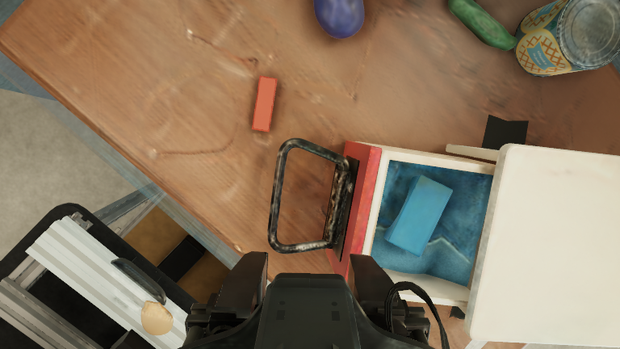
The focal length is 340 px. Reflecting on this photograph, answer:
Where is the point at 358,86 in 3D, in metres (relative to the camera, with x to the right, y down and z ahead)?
(0.046, -0.083, 0.323)

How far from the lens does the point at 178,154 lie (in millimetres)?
315

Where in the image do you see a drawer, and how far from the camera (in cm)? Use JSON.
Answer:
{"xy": [356, 225], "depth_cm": 25.5}

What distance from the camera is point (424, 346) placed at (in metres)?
0.12

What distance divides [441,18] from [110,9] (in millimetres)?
295

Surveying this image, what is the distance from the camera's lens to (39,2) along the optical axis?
0.28m

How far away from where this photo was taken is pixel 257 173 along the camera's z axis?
12.83 inches

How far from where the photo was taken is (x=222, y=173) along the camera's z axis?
0.32 metres

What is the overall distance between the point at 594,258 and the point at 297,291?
0.875 ft

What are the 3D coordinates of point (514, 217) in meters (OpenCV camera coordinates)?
(0.148, 0.031, 0.247)

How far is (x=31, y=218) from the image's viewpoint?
0.95 meters

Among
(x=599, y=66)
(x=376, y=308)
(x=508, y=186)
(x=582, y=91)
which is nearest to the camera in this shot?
(x=376, y=308)

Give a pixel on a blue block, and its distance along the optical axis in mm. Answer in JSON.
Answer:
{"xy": [433, 202], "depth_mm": 271}

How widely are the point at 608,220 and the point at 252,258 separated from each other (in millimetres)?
266

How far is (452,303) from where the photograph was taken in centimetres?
27.1

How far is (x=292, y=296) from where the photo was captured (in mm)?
108

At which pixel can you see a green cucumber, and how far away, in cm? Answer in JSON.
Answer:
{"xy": [494, 39], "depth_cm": 31.3}

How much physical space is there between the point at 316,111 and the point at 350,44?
6.8cm

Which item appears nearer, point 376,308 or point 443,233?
point 376,308

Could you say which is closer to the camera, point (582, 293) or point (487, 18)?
point (582, 293)

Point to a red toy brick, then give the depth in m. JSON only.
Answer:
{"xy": [264, 102], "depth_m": 0.305}
